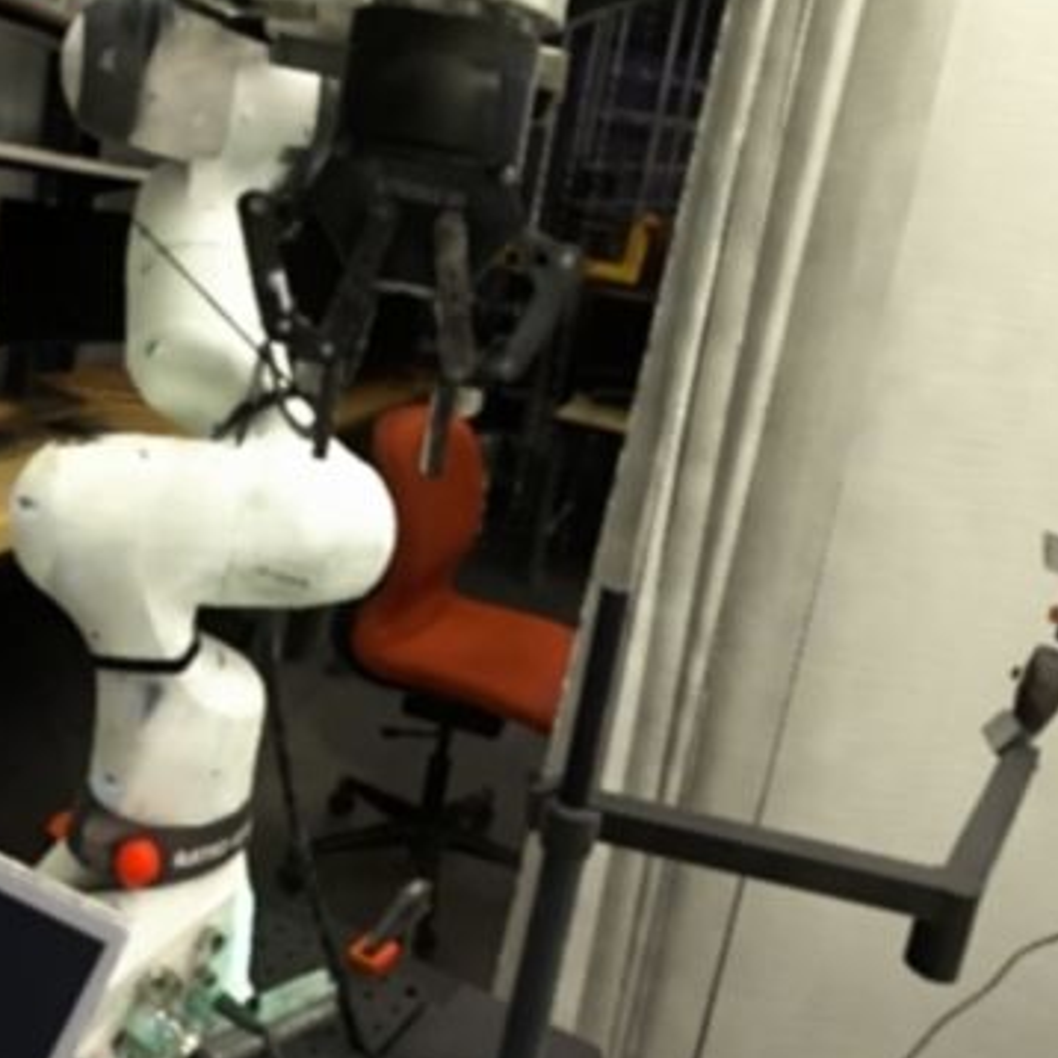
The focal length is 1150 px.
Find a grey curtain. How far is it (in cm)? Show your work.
Pixel: (758, 338)
Endpoints: (727, 14), (942, 64)
Apparent size = √((942 − 727)² + (64 − 14)²) = 221 px
True size ≈ 22.3 cm
Depth = focal length × true size ÷ apparent size = 1150 × 22.3 ÷ 221 = 116.0 cm
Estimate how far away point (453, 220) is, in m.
0.44
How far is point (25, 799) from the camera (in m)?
1.10
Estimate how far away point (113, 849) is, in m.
0.76
